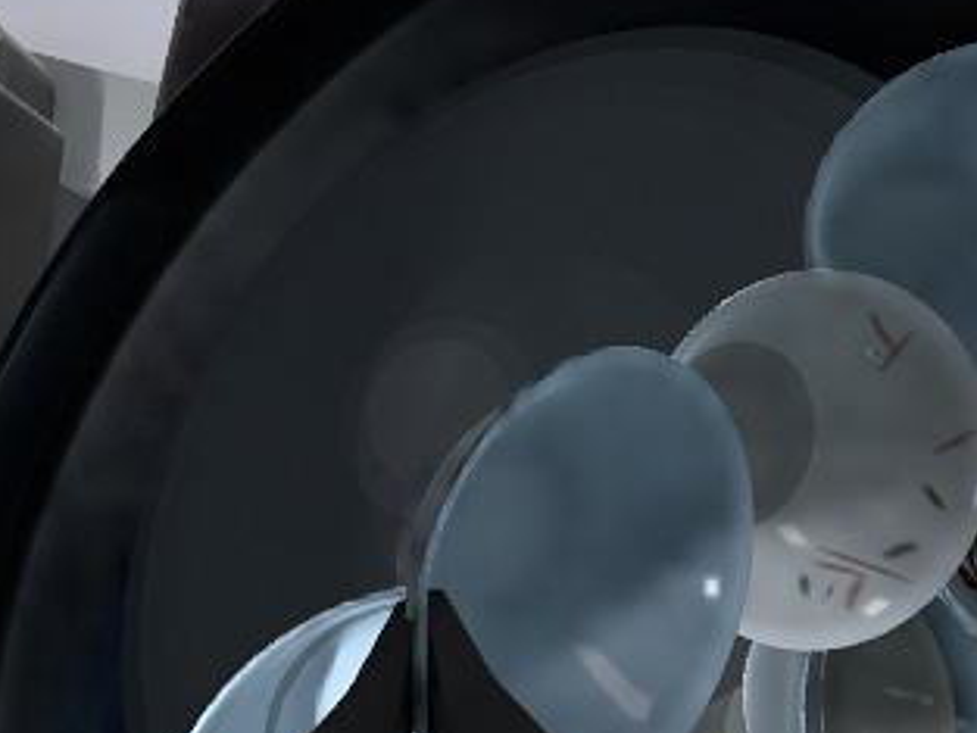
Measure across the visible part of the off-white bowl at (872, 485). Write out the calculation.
Real size ≈ 14.8 cm
Edges: (804, 271), (889, 629)
Size in pixels = √((889 − 804)² + (629 − 271)²) = 368 px
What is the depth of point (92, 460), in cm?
13.6
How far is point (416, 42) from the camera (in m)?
0.148
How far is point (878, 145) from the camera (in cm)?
25.0
